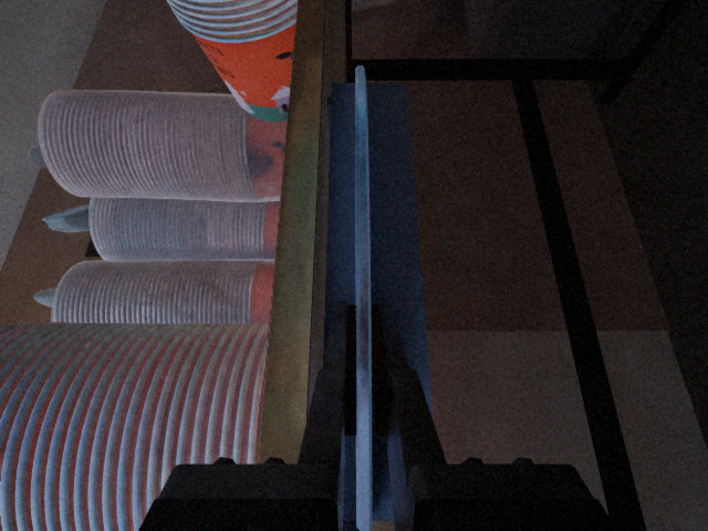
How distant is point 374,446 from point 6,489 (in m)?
0.22

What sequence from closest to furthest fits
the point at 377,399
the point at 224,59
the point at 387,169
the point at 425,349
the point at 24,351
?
the point at 377,399 → the point at 425,349 → the point at 387,169 → the point at 24,351 → the point at 224,59

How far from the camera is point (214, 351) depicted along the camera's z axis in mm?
260

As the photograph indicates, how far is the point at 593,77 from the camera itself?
0.91 metres

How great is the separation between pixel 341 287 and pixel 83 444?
0.18 meters

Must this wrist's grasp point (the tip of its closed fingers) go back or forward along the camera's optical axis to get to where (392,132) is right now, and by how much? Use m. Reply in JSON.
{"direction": "forward", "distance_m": 0.066}

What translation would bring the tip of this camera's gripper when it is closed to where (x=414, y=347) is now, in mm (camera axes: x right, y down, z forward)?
(21, 13, 20)

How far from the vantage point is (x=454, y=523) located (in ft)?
0.17

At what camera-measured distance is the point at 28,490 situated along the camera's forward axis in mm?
223

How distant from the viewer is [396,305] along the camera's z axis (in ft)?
0.56

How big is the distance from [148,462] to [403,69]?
2.915 ft

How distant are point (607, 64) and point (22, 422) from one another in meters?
1.12

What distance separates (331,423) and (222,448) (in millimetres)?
174

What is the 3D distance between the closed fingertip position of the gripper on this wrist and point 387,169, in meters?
0.09

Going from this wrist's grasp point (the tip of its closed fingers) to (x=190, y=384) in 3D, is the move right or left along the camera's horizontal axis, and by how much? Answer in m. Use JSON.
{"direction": "left", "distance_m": 0.101}

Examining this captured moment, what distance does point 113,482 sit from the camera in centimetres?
22.3

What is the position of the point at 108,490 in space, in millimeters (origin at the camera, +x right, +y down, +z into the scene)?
(-134, 123, 220)

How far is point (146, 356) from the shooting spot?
0.860 ft

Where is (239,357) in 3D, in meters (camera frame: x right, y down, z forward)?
(-0.073, 0.059, 0.255)

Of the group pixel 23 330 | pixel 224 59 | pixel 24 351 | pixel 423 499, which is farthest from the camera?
pixel 224 59

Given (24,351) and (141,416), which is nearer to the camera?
(141,416)

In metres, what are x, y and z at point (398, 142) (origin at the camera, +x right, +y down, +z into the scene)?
(0.023, -0.063, 0.206)

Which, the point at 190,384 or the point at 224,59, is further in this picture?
the point at 224,59

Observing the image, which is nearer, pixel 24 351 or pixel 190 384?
pixel 190 384

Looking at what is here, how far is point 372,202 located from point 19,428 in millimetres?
236

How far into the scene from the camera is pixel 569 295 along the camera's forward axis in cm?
67.0

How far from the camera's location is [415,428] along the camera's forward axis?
0.08 meters
